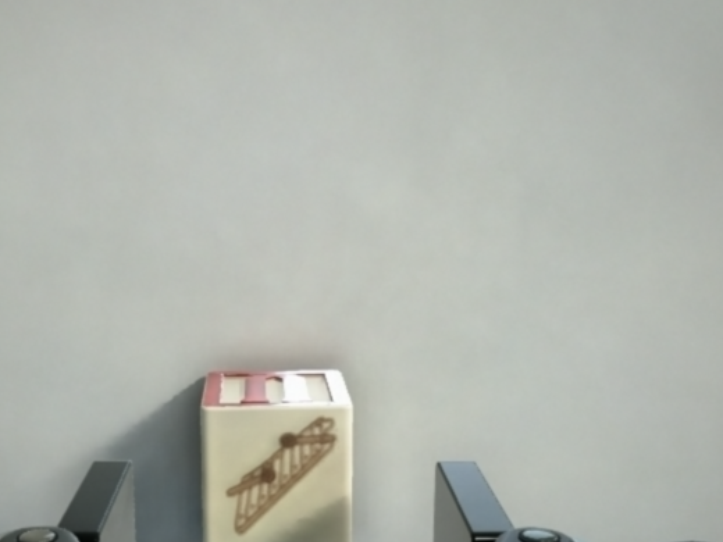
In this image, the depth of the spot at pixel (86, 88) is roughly 0.217 m.
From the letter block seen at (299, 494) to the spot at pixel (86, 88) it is 0.096 m.
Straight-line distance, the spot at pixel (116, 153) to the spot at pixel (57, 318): 0.039 m.
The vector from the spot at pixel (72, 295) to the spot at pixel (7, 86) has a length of 0.047 m.
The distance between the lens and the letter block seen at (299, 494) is 0.204 m.
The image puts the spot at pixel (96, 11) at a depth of 0.215 m.
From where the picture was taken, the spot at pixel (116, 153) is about 0.220 m away.
